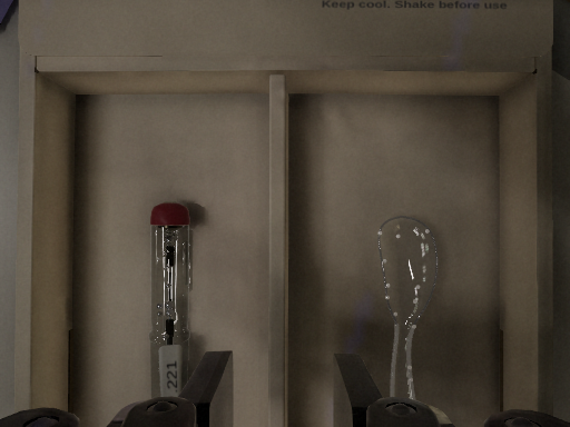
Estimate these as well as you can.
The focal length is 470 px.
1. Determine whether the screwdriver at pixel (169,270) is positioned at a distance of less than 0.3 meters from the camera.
yes
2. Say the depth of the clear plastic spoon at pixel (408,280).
0.185 meters
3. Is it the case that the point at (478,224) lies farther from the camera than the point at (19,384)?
yes
